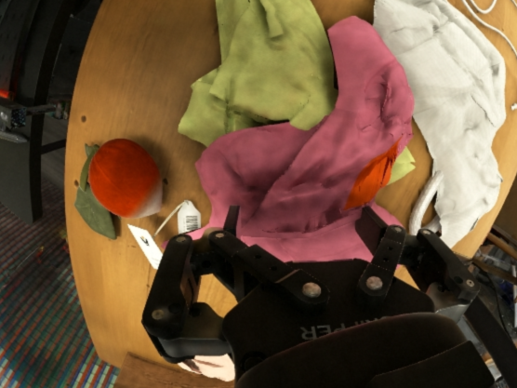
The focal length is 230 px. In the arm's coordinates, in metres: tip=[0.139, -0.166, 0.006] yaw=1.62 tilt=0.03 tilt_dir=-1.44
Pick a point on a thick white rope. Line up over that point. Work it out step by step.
Thick white rope: pixel (430, 188)
Where the gripper would land: (292, 189)
Gap right in the image ≈ 0.149 m
Gap up in the image ≈ 0.008 m
Image right, in the arm's axes = (cos(yaw), sin(yaw)) = (cos(1.62), sin(1.62)) = (-0.049, 0.999)
Image up, in the arm's axes = (-sin(yaw), cos(yaw)) = (-0.999, -0.049)
Move = gap right · image right + gap up · image up = 0.149 · (-0.049, 0.999) + 0.008 · (-0.999, -0.049) = (-0.015, 0.148) m
Target = tip + move = (0.139, -0.166) + (-0.015, 0.148) = (0.124, -0.018) m
Length of the move = √((-0.015)² + 0.148²) = 0.149 m
Lined up already (within 0.02 m)? 0.149 ≥ 0.02, so no
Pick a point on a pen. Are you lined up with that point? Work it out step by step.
Pen: pixel (16, 137)
Where the gripper would land: (292, 189)
Gap right in the image ≈ -0.315 m
Gap up in the image ≈ 0.071 m
Image right, in the arm's axes = (cos(yaw), sin(yaw)) = (cos(1.62), sin(1.62)) = (-0.049, 0.999)
Image up, in the arm's axes = (-sin(yaw), cos(yaw)) = (-0.999, -0.049)
Move = gap right · image right + gap up · image up = -0.315 · (-0.049, 0.999) + 0.071 · (-0.999, -0.049) = (-0.055, -0.318) m
Target = tip + move = (0.139, -0.166) + (-0.055, -0.318) = (0.084, -0.484) m
Length of the move = √((-0.055)² + (-0.318)²) = 0.323 m
Lined up (within 0.02 m)? 0.323 ≥ 0.02, so no
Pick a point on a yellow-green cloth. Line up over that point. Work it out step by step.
Yellow-green cloth: pixel (271, 25)
Where the gripper would land: (292, 189)
Gap right in the image ≈ -0.023 m
Gap up in the image ≈ 0.134 m
Image right, in the arm's axes = (cos(yaw), sin(yaw)) = (cos(1.62), sin(1.62)) = (-0.049, 0.999)
Image up, in the arm's axes = (-sin(yaw), cos(yaw)) = (-0.999, -0.049)
Move = gap right · image right + gap up · image up = -0.023 · (-0.049, 0.999) + 0.134 · (-0.999, -0.049) = (-0.133, -0.030) m
Target = tip + move = (0.139, -0.166) + (-0.133, -0.030) = (0.006, -0.196) m
Length of the move = √((-0.133)² + (-0.030)²) = 0.136 m
Lined up already (within 0.02 m)? 0.136 ≥ 0.02, so no
